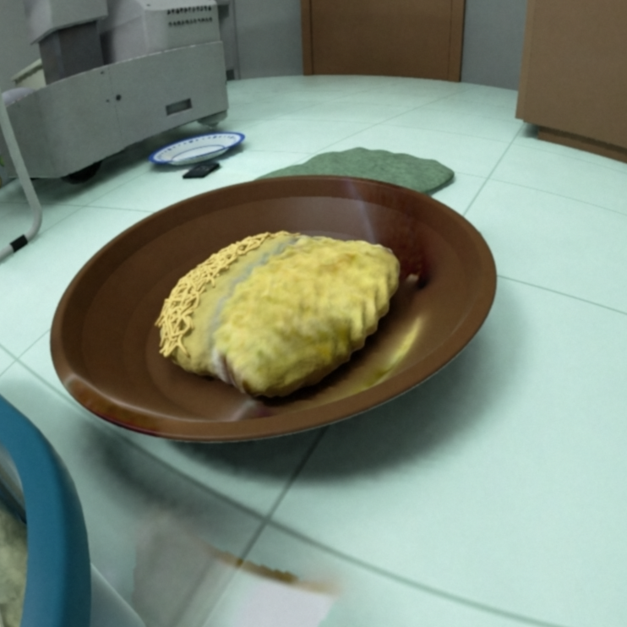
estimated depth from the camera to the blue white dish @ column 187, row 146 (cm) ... 88.3
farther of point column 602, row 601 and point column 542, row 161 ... point column 542, row 161
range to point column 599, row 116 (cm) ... 71.0
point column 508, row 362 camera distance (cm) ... 28.2
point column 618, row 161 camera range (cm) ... 75.0
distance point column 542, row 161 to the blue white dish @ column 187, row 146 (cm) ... 75.6
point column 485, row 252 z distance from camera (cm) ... 27.9
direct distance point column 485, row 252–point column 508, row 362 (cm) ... 8.4
